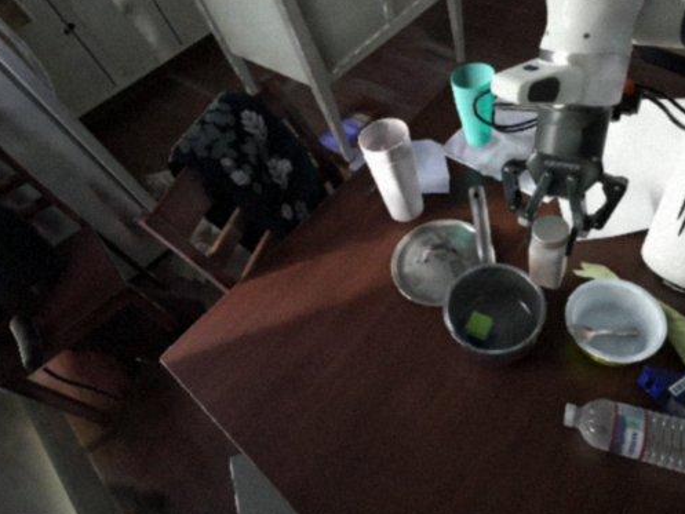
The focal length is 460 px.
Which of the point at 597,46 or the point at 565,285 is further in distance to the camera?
the point at 565,285

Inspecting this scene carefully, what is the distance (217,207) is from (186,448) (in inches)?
38.19

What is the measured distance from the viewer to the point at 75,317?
4.923ft

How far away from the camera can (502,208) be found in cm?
86.1

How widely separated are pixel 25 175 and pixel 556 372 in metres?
1.653

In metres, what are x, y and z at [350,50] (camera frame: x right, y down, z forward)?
(0.047, -0.883, 1.944)

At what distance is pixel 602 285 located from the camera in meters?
0.649

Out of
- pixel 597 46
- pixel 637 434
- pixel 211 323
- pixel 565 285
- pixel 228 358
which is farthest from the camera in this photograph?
pixel 211 323

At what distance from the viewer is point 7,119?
1.620 m

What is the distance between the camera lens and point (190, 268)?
6.915ft

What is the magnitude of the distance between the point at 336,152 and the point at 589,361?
1.844 meters

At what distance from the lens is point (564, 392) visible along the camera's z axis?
25.03 inches

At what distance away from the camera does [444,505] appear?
61.2cm

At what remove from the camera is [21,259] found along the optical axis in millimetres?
1515

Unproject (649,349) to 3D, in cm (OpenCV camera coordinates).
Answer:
(42.3, 12.7, 57.5)

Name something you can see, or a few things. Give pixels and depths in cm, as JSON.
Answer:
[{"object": "chair", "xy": [237, 152], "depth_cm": 95.2}, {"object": "spice jar", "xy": [551, 263], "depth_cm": 52.0}, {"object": "metal pot", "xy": [487, 296], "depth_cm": 75.7}, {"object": "bowl", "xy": [645, 314], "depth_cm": 62.7}]

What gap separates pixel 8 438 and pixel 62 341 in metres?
0.315

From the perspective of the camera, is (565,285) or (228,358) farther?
(228,358)
